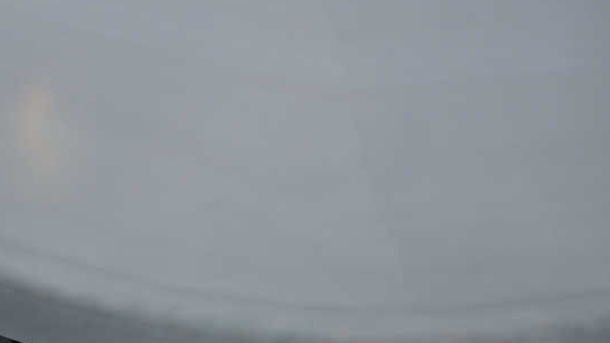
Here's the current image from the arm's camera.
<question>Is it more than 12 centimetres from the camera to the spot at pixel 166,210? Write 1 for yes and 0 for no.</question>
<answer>0</answer>
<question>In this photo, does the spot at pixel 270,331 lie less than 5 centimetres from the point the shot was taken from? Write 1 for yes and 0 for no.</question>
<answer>0</answer>
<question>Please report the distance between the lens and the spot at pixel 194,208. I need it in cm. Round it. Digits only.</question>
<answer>8</answer>
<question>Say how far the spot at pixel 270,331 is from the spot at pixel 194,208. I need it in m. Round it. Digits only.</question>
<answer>0.01</answer>
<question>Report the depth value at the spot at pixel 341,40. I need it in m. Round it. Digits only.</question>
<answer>0.08</answer>
